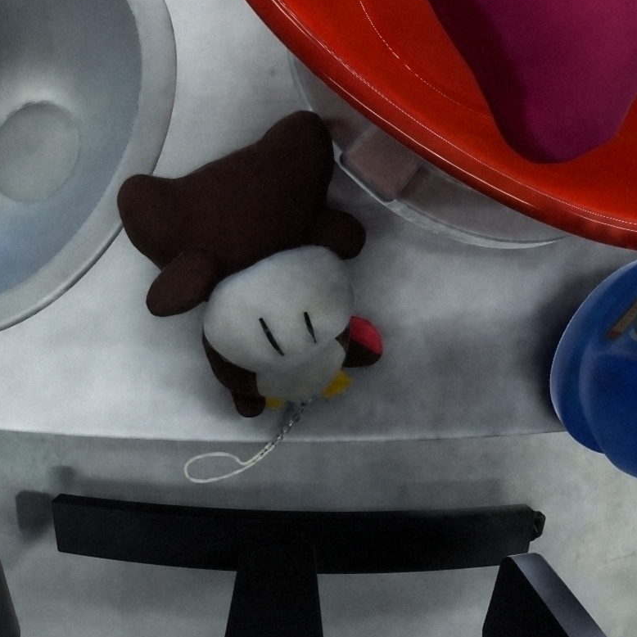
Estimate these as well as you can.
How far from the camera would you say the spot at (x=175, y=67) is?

14.4 centimetres

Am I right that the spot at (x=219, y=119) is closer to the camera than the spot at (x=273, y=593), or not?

yes

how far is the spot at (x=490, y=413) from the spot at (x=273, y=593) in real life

35.4 centimetres

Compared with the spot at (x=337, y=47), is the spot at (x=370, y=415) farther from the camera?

yes

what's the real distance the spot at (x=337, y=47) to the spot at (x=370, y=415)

10.1 centimetres

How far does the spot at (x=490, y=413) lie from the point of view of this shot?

15.4 centimetres

